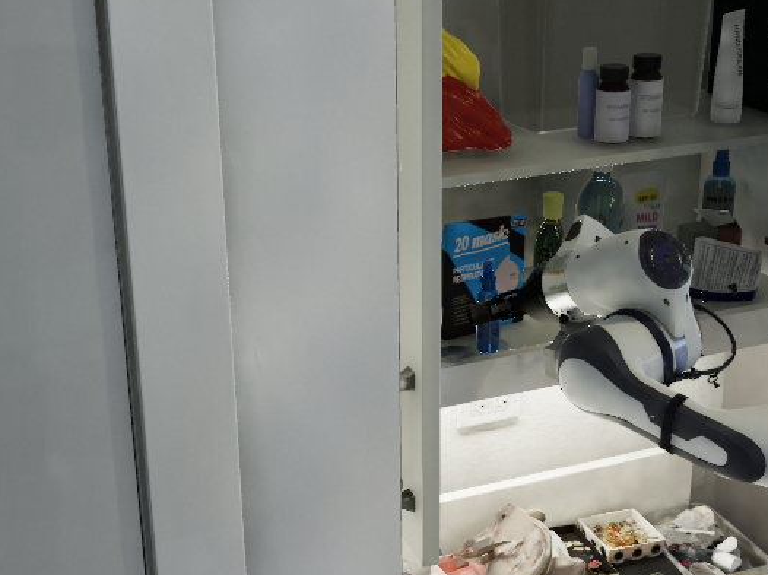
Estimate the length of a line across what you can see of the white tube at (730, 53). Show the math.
Physical span ≈ 15.6 cm
Endpoints: (724, 123), (734, 11)
Apparent span = √((734 − 724)² + (123 − 11)²) = 112 px
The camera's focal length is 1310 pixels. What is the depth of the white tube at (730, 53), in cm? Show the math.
Distance = focal length × physical span / apparent span = 1310 × 15.6 / 112 = 182.5 cm
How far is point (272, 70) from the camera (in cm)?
104.5
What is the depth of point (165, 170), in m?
1.026
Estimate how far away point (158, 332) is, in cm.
107.0
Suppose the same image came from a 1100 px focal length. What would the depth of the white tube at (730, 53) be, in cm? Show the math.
Distance = focal length × physical span / apparent span = 1100 × 15.6 / 112 = 153.2 cm
